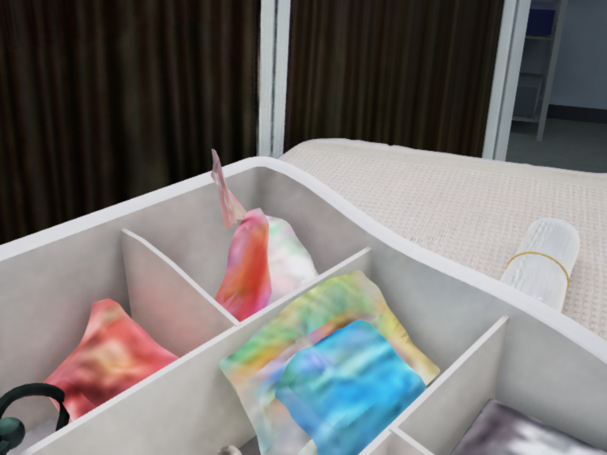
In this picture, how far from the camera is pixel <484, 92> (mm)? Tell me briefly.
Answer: Depth: 1321mm.
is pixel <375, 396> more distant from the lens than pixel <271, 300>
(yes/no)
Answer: no
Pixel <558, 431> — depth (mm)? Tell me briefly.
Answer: Somewhere near 161mm.
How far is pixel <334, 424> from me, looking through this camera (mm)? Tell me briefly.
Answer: 149mm, roughly.
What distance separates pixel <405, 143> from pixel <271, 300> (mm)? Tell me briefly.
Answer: 1078mm
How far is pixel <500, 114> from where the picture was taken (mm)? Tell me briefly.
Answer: Roughly 1351mm.
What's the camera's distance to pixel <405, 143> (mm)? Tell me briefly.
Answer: Maybe 1223mm.
